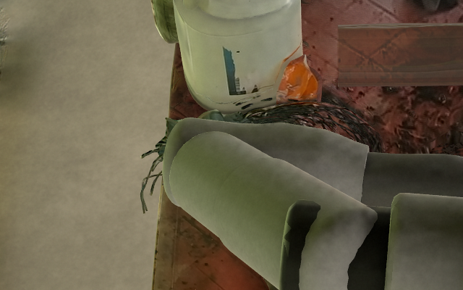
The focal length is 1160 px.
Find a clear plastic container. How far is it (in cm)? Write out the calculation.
Position in the image: (381, 43)
Edges: (399, 23), (400, 86)
Size in pixels = √((400 − 399)² + (86 − 23)²) = 63 px
Actual size ≈ 8.6 cm
Distance from the camera = focal length × actual size ÷ size in pixels = 1160 × 8.6 ÷ 63 = 158.3 cm
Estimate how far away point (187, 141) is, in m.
1.09
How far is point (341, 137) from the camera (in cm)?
109.2
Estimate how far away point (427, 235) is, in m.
0.80
